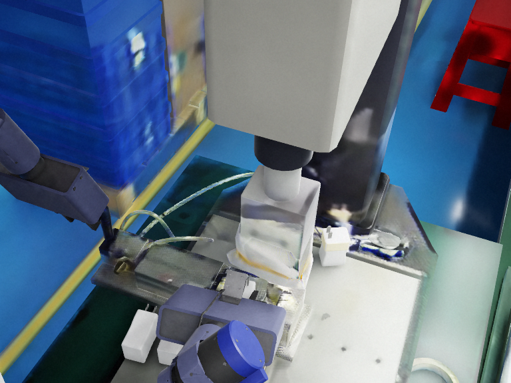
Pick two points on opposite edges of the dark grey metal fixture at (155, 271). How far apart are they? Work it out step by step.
Physical span: about 10.0 cm
Edges: (145, 303), (165, 243)
Apparent span = sqrt((165 - 145)^2 + (303 - 243)^2) = 63 px
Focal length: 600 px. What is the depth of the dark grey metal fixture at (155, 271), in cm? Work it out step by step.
Depth = focal length * physical span / apparent span = 600 * 10.0 / 63 = 95.2 cm
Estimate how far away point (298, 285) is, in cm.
81.3
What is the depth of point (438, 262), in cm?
115.8
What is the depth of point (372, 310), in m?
0.969
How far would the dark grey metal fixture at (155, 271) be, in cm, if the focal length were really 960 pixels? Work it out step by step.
Depth = focal length * physical span / apparent span = 960 * 10.0 / 63 = 152.4 cm
